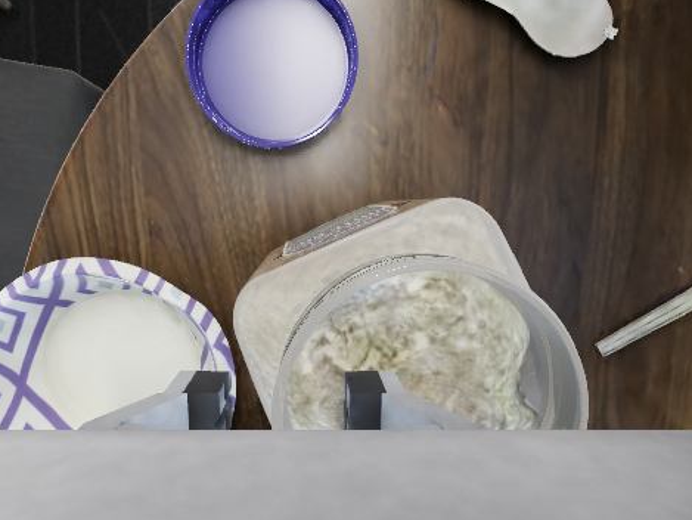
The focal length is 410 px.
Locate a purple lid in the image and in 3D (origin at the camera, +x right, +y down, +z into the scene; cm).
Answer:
(291, 21), at (-3.3, -13.6, 23.7)

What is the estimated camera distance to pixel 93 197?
0.240 metres

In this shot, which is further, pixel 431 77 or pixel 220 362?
pixel 431 77

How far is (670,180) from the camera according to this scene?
0.909 feet

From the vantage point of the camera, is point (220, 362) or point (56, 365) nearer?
point (220, 362)

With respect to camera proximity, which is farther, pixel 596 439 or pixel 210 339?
pixel 210 339

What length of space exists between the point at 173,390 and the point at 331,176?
0.177 meters

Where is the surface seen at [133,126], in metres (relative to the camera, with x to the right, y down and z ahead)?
(-0.128, -0.080, 0.237)

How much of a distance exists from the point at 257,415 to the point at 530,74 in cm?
27.2

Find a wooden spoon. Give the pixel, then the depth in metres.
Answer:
[555,31], 0.255 metres

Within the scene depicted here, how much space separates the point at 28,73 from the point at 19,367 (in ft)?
2.802

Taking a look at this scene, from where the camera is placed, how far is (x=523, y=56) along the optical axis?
25.7 centimetres

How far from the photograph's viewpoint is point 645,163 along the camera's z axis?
27.4 cm

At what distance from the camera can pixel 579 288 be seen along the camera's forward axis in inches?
11.06

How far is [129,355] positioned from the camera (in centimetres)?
25.4

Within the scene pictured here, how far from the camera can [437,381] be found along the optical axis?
0.147 metres

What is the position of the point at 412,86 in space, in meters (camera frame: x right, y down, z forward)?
(0.037, -0.103, 0.252)

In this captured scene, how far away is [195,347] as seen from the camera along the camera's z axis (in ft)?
0.842

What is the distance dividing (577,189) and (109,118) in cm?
28.8
